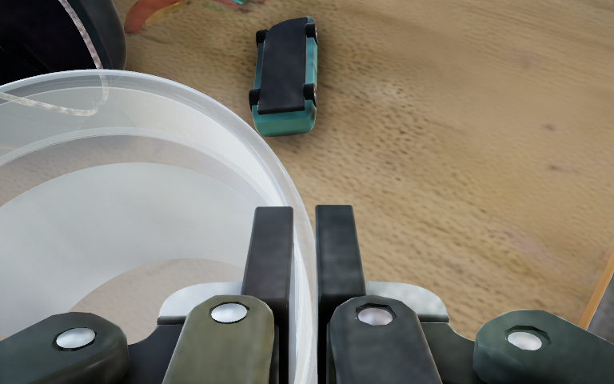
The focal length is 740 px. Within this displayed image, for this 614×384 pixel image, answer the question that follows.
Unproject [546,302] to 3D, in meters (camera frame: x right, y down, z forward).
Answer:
(0.086, 0.040, 0.263)

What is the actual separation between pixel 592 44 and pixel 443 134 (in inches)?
3.04

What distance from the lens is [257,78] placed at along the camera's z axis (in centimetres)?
31.9

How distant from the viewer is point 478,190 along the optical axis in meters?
0.291

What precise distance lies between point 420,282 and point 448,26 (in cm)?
12.7

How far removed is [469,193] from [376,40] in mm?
91

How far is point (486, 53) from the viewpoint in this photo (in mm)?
324

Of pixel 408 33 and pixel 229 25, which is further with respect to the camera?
pixel 229 25

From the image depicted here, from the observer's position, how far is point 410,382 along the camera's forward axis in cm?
8.3

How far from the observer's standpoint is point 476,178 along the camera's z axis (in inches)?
11.56

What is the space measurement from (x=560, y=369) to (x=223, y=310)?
0.139 feet

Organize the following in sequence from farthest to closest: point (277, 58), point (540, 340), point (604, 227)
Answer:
point (277, 58) > point (604, 227) > point (540, 340)

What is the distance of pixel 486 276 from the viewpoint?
0.272m

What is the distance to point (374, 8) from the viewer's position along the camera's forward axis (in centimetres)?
34.9

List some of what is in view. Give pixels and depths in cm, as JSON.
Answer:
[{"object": "toy car", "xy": [295, 61], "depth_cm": 32.0}]

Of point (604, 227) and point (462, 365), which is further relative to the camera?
point (604, 227)

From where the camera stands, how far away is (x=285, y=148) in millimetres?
318

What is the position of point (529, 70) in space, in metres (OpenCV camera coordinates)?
(0.095, -0.052, 0.315)
